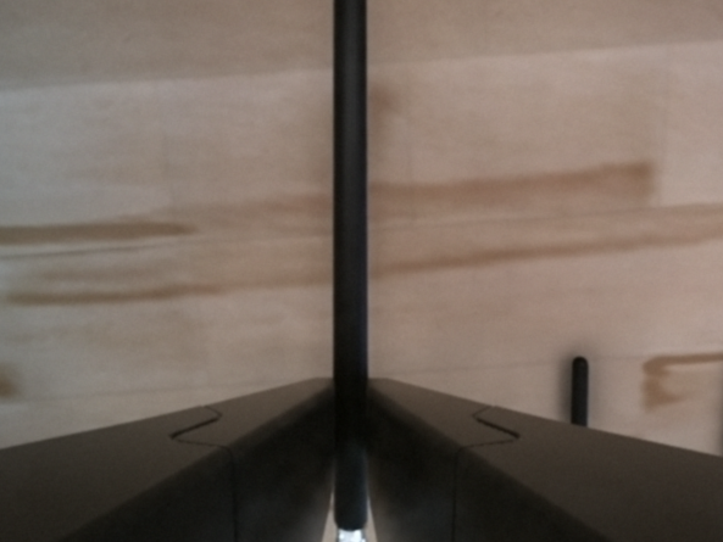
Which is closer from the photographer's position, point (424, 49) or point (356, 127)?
point (356, 127)

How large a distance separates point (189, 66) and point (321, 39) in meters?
0.035

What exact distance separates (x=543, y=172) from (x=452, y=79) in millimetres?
35

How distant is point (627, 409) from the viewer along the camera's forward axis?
140 mm

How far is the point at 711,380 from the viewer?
0.456 feet

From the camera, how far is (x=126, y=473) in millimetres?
24

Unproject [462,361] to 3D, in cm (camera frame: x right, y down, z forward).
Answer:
(3.0, 2.7, 13.6)

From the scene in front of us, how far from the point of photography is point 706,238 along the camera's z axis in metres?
0.130

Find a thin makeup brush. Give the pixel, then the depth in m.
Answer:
[577,368], 0.132 m

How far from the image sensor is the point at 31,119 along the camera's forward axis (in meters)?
0.119

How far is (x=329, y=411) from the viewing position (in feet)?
0.219

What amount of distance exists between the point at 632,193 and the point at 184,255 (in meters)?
0.126

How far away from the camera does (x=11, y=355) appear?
13.1 centimetres

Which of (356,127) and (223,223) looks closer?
(356,127)

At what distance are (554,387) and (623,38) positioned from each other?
0.099 metres

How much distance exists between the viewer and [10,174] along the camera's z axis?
0.121m

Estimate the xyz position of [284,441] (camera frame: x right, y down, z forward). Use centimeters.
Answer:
(-0.7, 1.6, 4.3)

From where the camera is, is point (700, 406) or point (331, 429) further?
point (700, 406)
